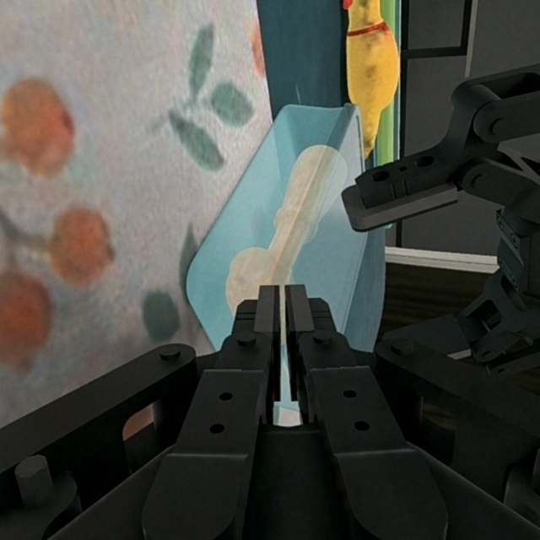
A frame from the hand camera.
| pixel (84,64) z distance from camera | 0.122 metres |
| real distance the clear blue plastic box @ (257,242) to pixel (174,509) | 0.127 metres |
| farther target (the clear blue plastic box @ (257,242), pixel (342,391)) | The clear blue plastic box @ (257,242) |
| camera depth of pixel (171,214) | 0.166 metres |
| distance camera to pixel (68,386) | 0.129 metres |
